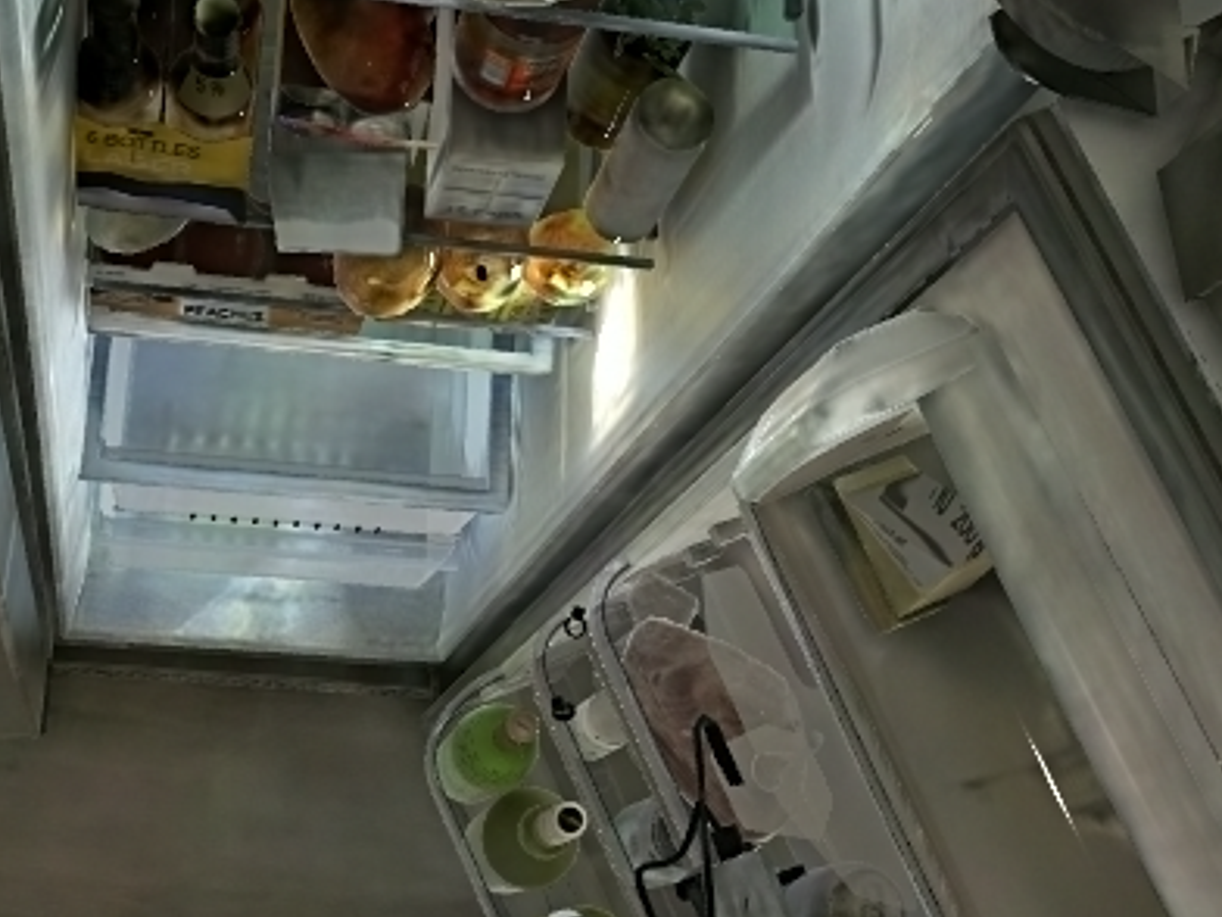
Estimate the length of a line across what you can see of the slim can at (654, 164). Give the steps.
Physical span: about 5.3 cm
Opposite edges: (614, 142), (682, 179)
Span in the image = sqrt((682 - 614)^2 + (179 - 142)^2) = 77 px
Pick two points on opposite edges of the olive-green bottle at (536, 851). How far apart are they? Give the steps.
Physical span: about 8.4 cm
Opposite edges: (511, 792), (551, 885)
Span in the image = sqrt((551 - 511)^2 + (885 - 792)^2) = 101 px
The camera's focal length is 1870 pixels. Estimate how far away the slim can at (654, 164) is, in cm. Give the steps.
Depth = focal length * physical span / span in the image = 1870 * 5.3 / 77 = 128.7 cm
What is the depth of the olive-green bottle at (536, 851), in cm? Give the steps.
Depth = focal length * physical span / span in the image = 1870 * 8.4 / 101 = 155.5 cm
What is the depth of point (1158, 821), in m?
0.813
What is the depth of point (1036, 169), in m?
0.779
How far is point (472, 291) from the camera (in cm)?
146.4
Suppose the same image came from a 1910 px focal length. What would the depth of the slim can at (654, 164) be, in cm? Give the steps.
Depth = focal length * physical span / span in the image = 1910 * 5.3 / 77 = 131.5 cm
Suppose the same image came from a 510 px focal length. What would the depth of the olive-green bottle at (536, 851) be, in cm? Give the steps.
Depth = focal length * physical span / span in the image = 510 * 8.4 / 101 = 42.4 cm
